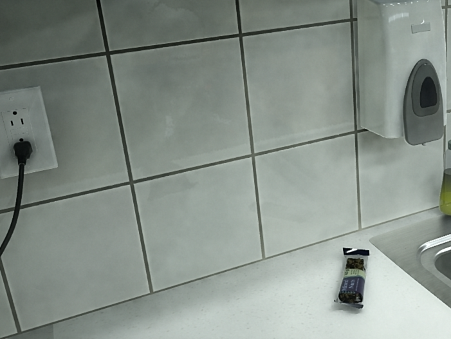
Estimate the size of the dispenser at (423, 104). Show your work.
True size ≈ 14.6 cm
Edge pixels: (423, 58), (423, 145)
Apparent size = 145 − 58 = 87 px
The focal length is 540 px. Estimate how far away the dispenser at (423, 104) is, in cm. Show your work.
Distance from the camera = focal length × true size / apparent size = 540 × 14.6 / 87 = 90.6 cm
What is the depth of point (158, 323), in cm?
82.2
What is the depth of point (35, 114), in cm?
74.9
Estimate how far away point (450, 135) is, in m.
1.077
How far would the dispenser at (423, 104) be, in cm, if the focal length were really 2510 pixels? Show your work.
Distance from the camera = focal length × true size / apparent size = 2510 × 14.6 / 87 = 421.2 cm
